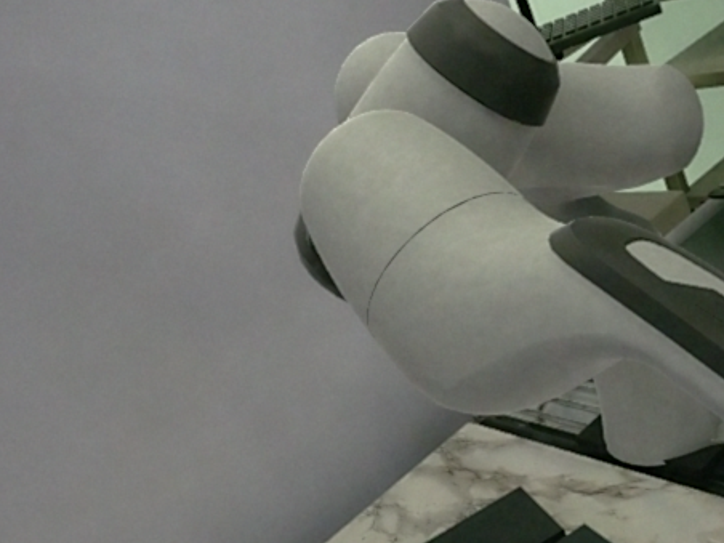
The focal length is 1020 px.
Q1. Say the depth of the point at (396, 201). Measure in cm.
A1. around 51.5 centimeters

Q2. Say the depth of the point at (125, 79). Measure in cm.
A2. around 104.4 centimeters

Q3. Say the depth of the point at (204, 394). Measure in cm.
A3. around 111.1 centimeters

